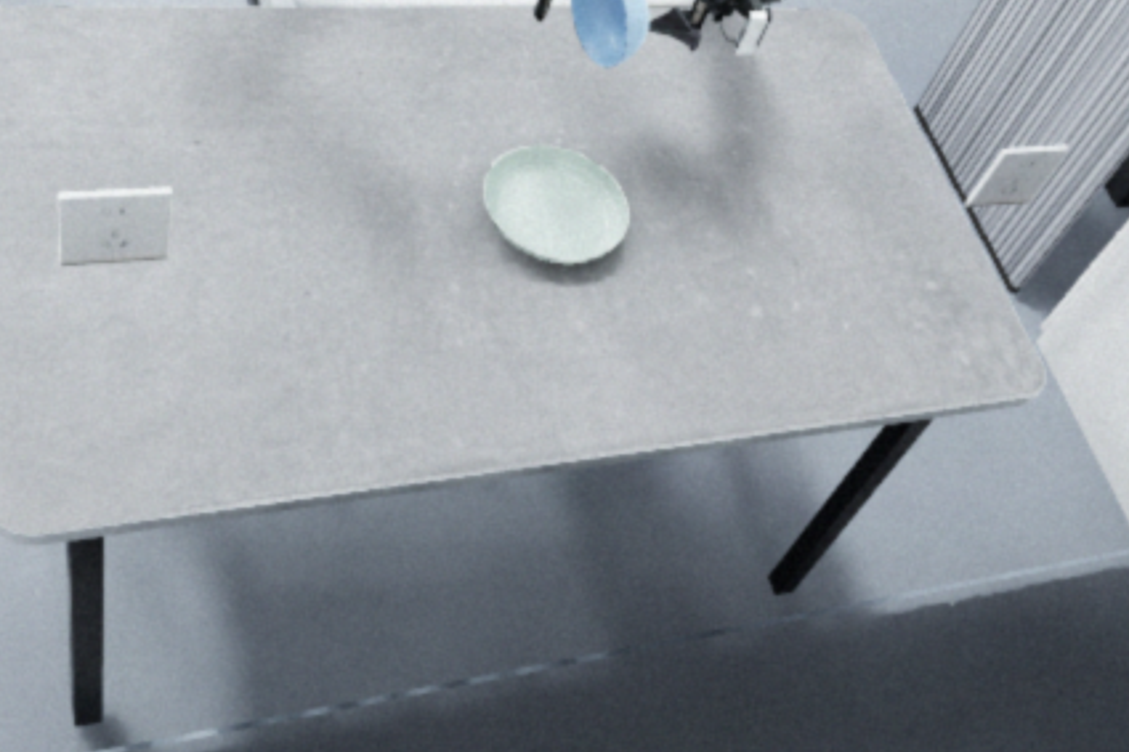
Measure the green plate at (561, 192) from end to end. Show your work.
Actual size: about 19.2 cm
Edge pixels: (486, 204), (626, 204)
Apparent size = 626 - 486 = 140 px
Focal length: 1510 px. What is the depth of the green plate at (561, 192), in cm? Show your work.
Depth = focal length * actual size / apparent size = 1510 * 19.2 / 140 = 207.1 cm
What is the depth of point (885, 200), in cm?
223.1
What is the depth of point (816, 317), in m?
2.060
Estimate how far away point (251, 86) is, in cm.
197.8
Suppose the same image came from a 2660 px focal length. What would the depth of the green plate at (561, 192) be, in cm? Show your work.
Depth = focal length * actual size / apparent size = 2660 * 19.2 / 140 = 364.8 cm
